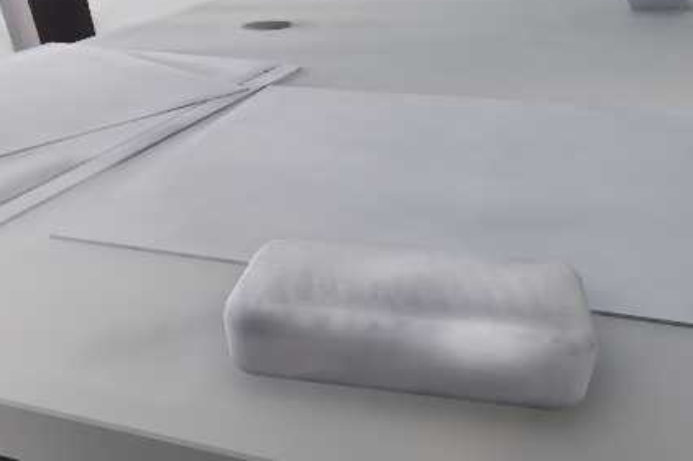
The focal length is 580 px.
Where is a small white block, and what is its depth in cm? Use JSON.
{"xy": [496, 343], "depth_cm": 13.5}
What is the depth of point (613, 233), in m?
0.216
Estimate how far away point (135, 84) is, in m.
0.390
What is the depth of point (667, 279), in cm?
19.0
